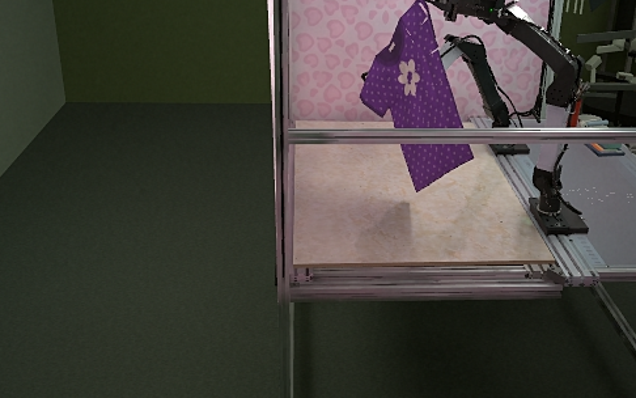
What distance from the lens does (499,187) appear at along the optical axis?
96.69 inches

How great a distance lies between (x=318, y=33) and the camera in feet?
9.61

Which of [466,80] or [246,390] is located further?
[466,80]

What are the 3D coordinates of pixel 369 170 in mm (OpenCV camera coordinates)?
(175, -95, 2573)

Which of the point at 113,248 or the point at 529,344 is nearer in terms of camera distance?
the point at 529,344

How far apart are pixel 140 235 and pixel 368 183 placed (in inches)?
65.28

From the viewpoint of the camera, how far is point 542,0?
114.20 inches

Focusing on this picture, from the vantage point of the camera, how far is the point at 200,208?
402.7 centimetres

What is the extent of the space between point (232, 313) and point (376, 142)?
157.2 centimetres

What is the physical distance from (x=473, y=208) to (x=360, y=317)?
3.207 feet

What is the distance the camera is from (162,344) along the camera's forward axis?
296.0 cm

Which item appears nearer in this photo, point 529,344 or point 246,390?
point 246,390

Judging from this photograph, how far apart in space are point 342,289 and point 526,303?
1.52m

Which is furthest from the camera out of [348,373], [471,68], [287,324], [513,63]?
[513,63]

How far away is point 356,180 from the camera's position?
2.50m

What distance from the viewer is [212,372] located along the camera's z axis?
110.63 inches

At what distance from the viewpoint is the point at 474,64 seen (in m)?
2.59

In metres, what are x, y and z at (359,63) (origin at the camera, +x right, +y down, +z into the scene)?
(0.162, -0.531, 2.989)

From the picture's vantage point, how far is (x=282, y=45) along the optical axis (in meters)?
1.70

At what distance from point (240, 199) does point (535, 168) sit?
7.292 feet

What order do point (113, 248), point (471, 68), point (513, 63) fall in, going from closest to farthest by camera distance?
point (471, 68) → point (513, 63) → point (113, 248)

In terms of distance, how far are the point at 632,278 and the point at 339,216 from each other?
83.1 cm

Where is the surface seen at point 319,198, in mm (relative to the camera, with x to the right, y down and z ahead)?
(7, -2, 2374)
